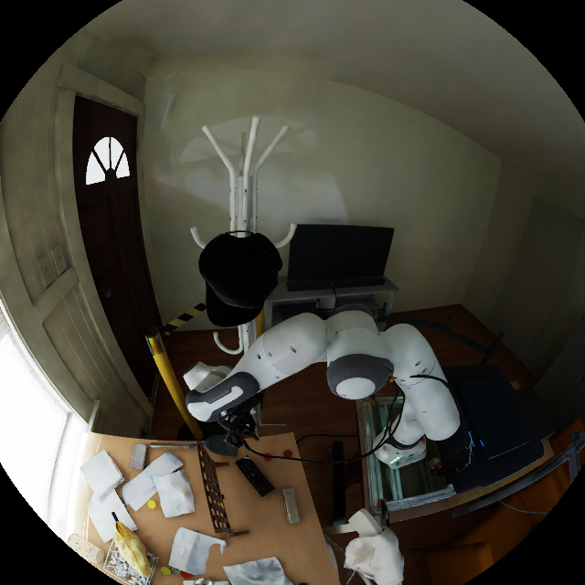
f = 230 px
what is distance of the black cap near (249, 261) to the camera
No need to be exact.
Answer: 19 inches
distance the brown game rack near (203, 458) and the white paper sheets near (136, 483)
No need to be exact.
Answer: 16 inches
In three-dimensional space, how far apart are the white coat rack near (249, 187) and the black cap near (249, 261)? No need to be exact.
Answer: 8 inches
